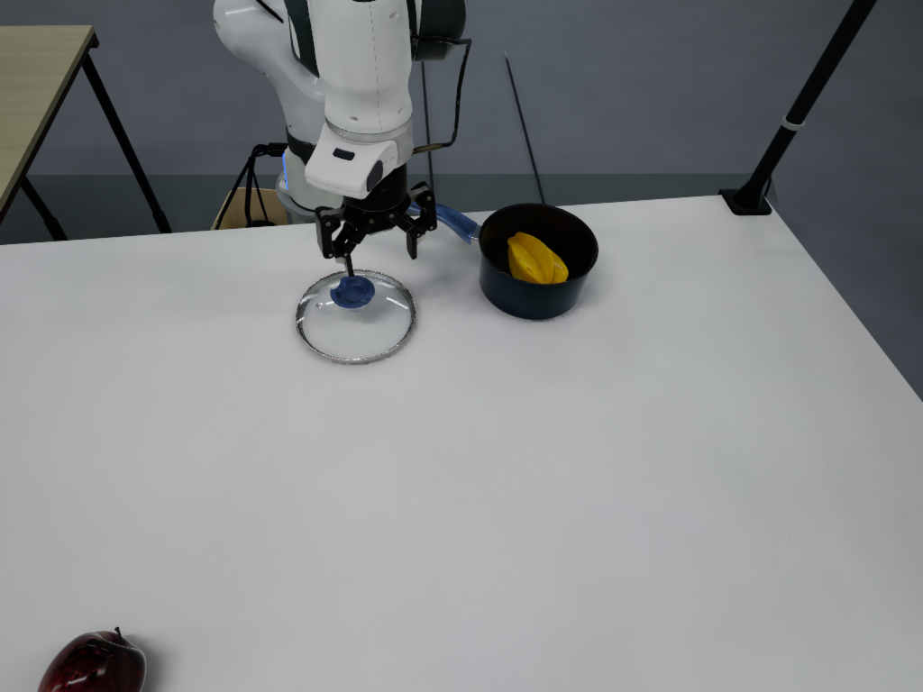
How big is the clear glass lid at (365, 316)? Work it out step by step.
True span ≈ 17.1 cm
Edge pixels: (295, 316), (416, 316)
Span in pixels = 416 − 295 = 121 px
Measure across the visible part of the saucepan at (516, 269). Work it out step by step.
True span ≈ 17.7 cm
Edge pixels: (516, 204), (516, 316)
Span in pixels = 316 − 204 = 112 px
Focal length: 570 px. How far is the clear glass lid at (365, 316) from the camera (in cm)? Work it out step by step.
Distance = focal length × true span ÷ span in pixels = 570 × 17.1 ÷ 121 = 80.6 cm
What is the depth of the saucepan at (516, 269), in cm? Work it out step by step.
Distance = focal length × true span ÷ span in pixels = 570 × 17.7 ÷ 112 = 90.1 cm
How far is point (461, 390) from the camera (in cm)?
76.3
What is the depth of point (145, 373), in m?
0.753
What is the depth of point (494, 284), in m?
0.816
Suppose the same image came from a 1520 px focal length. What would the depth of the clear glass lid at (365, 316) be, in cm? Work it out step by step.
Distance = focal length × true span ÷ span in pixels = 1520 × 17.1 ÷ 121 = 214.8 cm
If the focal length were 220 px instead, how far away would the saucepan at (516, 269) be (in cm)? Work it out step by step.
Distance = focal length × true span ÷ span in pixels = 220 × 17.7 ÷ 112 = 34.8 cm
